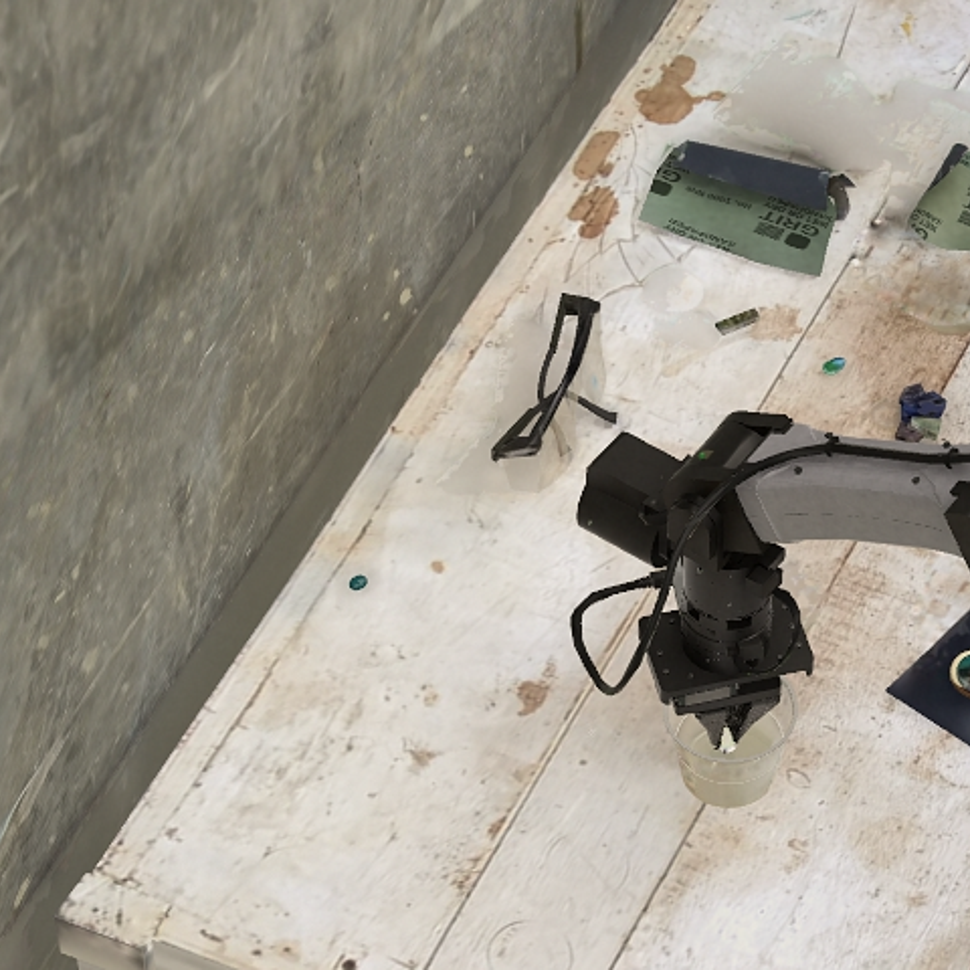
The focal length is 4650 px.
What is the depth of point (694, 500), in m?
2.836
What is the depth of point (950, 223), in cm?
340.2
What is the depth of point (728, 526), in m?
2.841
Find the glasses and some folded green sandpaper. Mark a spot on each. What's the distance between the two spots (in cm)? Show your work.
Glasses: pixel (558, 409), depth ~ 323.8 cm
Folded green sandpaper: pixel (774, 227), depth ~ 341.1 cm
Offset in the image plane ~ 21.1 cm
Depth offset = 341.1 - 323.8 = 17.3 cm
Distance = sqrt(offset in the image plane**2 + depth offset**2) = sqrt(21.1**2 + 17.3**2) = 27.3 cm
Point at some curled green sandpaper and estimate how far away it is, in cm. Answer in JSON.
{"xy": [956, 197], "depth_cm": 341.0}
